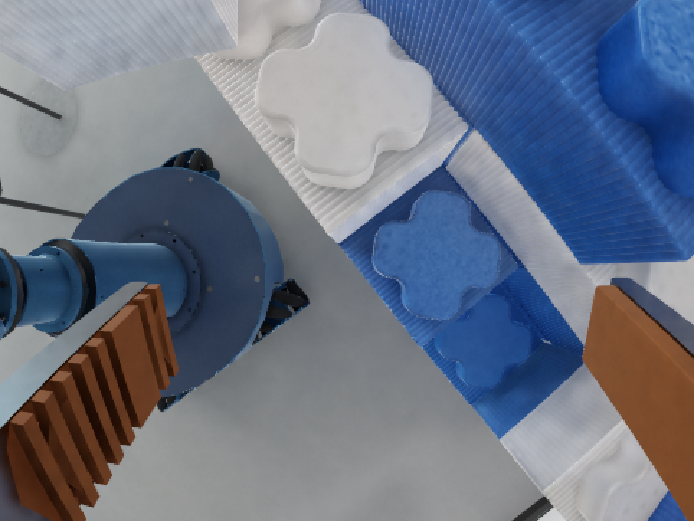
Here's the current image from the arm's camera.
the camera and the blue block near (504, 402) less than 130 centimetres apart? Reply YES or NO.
YES
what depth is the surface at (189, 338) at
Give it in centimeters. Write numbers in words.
one hundred two centimetres
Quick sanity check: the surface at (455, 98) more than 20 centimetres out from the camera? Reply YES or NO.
YES
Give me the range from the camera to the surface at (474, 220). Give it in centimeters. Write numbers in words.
fifty-two centimetres
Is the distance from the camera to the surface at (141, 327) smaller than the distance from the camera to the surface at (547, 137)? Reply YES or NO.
YES
